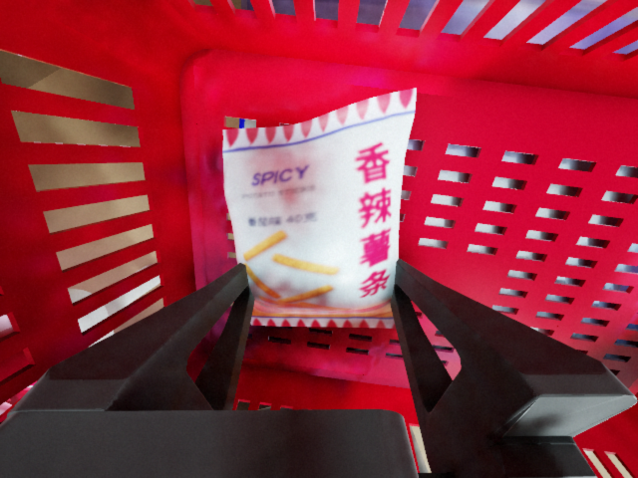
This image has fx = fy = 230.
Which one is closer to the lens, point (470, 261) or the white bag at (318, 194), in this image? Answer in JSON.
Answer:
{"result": "white bag at (318, 194)"}
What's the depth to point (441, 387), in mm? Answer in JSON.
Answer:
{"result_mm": 86}
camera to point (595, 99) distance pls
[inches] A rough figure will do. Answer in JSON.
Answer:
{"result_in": 4}
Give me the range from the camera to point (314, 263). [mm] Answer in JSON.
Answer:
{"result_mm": 89}
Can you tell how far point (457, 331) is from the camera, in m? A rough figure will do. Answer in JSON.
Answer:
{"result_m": 0.06}
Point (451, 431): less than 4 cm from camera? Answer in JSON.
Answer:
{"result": false}
